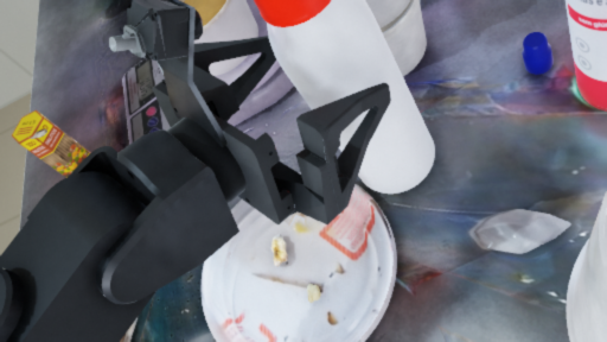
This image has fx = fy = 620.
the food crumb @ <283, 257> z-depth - 0.501 meters
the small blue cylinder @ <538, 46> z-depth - 0.476 meters
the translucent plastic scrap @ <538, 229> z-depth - 0.431 meters
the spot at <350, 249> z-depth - 0.489 meters
